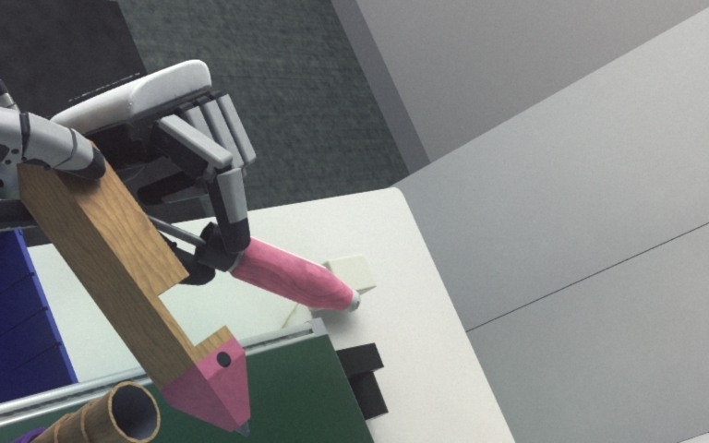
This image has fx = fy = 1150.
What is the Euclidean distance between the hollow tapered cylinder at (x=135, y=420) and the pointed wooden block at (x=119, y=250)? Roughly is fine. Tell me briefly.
About 0.4 m.

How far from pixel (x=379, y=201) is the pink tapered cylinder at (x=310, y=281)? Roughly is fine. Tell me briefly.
Approximately 1.4 m.

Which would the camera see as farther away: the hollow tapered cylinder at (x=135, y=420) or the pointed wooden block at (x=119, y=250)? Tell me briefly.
Looks like the hollow tapered cylinder.

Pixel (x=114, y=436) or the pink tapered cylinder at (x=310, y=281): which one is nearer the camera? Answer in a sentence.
The pink tapered cylinder at (x=310, y=281) is in front.

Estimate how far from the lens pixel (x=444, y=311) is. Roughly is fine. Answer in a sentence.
That's 2.1 m.

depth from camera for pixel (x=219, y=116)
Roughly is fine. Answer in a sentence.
I'd estimate 0.7 m.

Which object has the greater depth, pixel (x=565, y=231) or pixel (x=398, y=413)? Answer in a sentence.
Pixel (x=565, y=231) lies farther out.

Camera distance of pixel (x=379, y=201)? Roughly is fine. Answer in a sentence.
It's about 2.1 m away.

